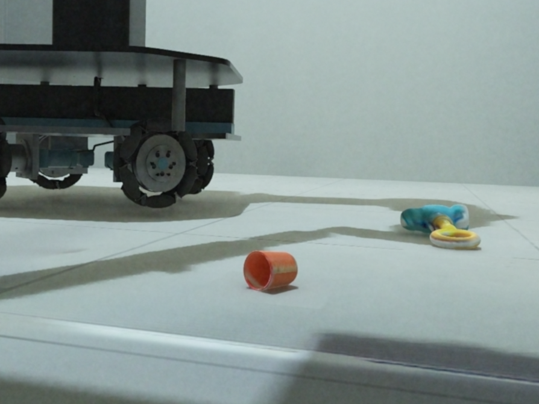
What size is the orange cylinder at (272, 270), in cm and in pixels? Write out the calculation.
True size ≈ 4.6 cm
Edge pixels: (242, 270), (297, 270)
Apparent size = 297 - 242 = 55 px
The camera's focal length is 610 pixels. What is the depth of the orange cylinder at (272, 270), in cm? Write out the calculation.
Distance = focal length · true size / apparent size = 610 · 4.6 / 55 = 51.0 cm
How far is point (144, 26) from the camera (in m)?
1.194
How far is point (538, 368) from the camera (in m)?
0.340
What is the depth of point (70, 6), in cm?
108.6
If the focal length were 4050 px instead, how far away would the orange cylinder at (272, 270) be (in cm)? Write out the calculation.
Distance = focal length · true size / apparent size = 4050 · 4.6 / 55 = 338.7 cm
